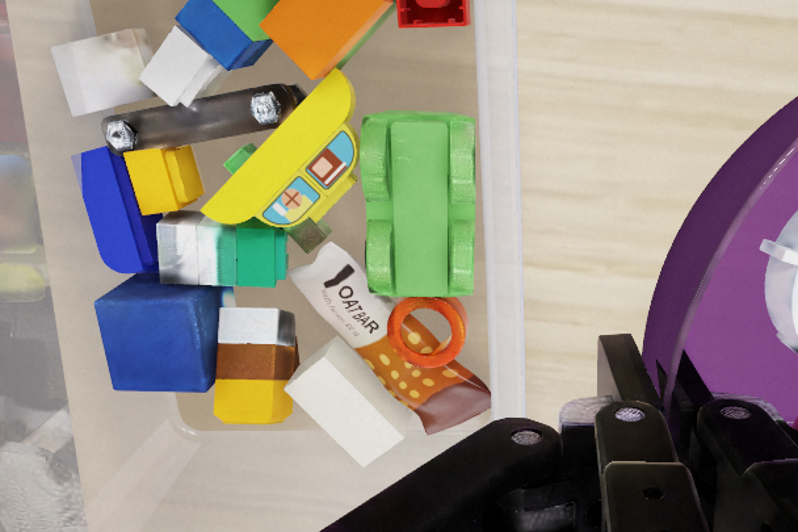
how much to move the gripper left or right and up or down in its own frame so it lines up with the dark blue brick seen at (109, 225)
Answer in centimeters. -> left 22.7cm, down 1.6cm
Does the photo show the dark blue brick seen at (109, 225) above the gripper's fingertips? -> yes
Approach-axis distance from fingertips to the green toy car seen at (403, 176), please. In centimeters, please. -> 21.6cm
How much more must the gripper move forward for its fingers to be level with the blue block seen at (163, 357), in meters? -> 0.201m
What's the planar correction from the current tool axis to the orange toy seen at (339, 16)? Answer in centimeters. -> left 10.0cm, up 8.1cm
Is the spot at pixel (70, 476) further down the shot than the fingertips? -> yes
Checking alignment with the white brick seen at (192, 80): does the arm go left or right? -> left
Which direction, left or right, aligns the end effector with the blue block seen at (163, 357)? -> left
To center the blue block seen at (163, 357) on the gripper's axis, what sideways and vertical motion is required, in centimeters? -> left 20.4cm, down 8.3cm
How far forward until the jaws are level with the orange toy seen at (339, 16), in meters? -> 0.196m
